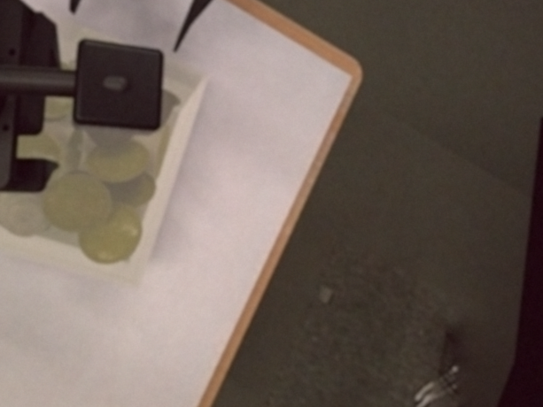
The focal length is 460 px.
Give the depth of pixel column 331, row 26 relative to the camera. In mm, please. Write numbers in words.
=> one thousand one hundred ninety-five millimetres
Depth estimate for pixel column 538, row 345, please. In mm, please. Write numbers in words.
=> one thousand two hundred ninety-three millimetres
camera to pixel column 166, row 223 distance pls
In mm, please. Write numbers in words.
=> four hundred seventy-two millimetres
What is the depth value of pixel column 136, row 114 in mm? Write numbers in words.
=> two hundred eleven millimetres
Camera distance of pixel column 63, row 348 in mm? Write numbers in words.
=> four hundred forty millimetres
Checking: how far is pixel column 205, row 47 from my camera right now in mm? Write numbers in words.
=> four hundred eighty-four millimetres
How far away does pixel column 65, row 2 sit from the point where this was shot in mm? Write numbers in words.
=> four hundred thirty-seven millimetres
